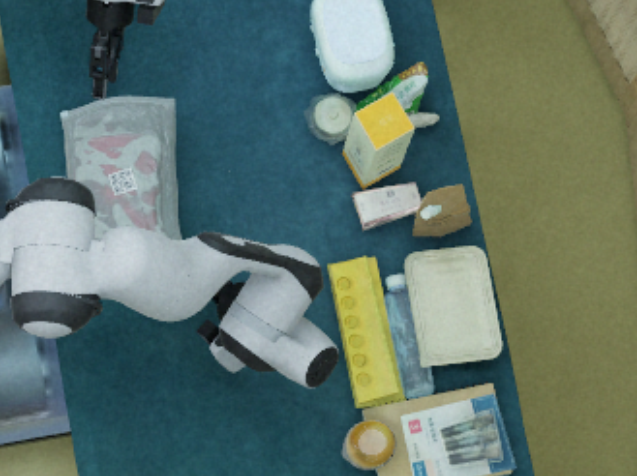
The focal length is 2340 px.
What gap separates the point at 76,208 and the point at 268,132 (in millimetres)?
752

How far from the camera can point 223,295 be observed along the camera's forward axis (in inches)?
139.55

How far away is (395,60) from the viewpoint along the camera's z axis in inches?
152.50

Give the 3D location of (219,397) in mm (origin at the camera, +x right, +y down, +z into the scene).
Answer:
(-156, 253, 3698)

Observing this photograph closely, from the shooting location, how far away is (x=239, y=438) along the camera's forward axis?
368.3cm

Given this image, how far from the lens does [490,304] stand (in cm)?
371.4

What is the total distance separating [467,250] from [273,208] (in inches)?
12.64

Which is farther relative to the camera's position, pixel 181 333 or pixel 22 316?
pixel 181 333

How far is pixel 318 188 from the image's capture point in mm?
3804

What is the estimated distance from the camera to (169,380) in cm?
369.9

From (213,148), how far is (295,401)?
1.440ft

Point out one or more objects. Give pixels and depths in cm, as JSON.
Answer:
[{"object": "clear plastic bottle", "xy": [409, 351], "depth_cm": 369.1}, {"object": "long yellow box", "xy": [359, 316], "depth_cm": 372.8}]

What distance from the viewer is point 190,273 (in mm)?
3178

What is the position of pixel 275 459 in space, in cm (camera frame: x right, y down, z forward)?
(-6.7, 34.9, 367.9)

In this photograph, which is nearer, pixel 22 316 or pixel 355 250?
pixel 22 316

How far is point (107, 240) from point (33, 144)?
2.304 ft

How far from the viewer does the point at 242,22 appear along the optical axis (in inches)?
152.37

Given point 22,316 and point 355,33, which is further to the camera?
point 355,33
